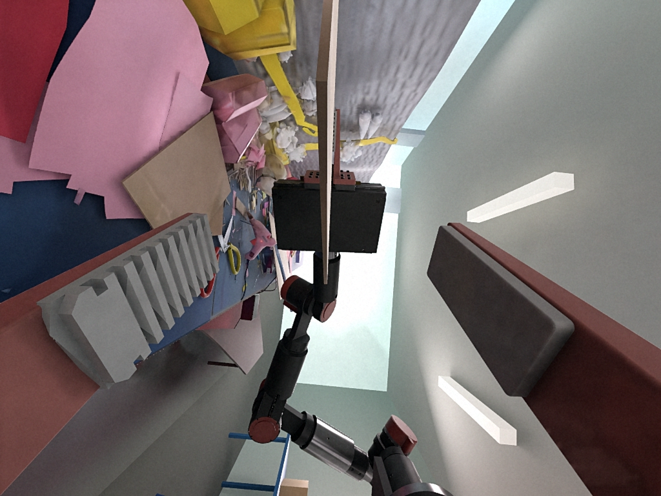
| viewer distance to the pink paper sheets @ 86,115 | 0.206 m |
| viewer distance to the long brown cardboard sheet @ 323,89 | 0.051 m |
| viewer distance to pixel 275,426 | 0.444 m |
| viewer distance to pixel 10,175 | 0.174 m |
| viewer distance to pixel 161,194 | 0.306 m |
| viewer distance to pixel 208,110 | 0.362 m |
